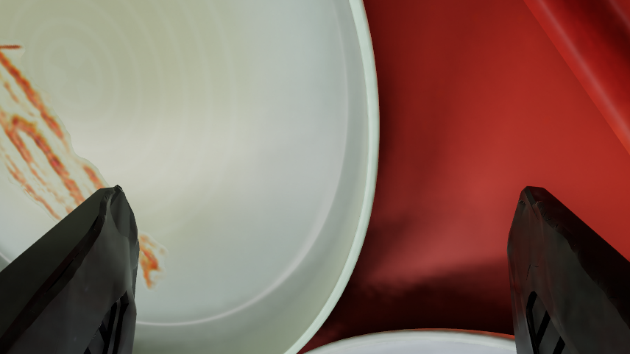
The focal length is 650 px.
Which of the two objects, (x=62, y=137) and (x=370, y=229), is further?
(x=62, y=137)

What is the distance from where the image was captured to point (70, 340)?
74mm

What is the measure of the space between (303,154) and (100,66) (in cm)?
6.0

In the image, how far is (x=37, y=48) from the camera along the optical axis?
0.175 metres

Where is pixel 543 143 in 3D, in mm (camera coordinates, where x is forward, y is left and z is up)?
(133, -47, 7)

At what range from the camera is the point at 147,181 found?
0.178 m

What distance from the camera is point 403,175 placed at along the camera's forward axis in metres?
0.150

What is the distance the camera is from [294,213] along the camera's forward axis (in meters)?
0.163

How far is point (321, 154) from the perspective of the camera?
153mm

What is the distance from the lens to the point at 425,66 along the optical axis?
14.1cm

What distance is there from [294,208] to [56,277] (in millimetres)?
93

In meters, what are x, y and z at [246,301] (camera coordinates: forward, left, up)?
(0.180, 0.019, -0.034)

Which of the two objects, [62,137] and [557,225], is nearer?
[557,225]

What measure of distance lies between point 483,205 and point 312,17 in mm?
56

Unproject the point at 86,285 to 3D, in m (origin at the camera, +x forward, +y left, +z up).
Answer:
(0.077, 0.027, -0.013)

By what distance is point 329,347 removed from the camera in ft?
0.486

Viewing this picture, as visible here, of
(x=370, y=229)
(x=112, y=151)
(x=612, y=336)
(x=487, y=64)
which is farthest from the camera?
(x=112, y=151)

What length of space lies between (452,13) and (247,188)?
2.62 inches

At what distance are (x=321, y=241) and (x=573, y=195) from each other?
0.060m

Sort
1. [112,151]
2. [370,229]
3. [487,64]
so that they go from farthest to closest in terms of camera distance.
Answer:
1. [112,151]
2. [370,229]
3. [487,64]

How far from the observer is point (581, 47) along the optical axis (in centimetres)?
12.4

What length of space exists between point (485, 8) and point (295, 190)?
0.203 ft
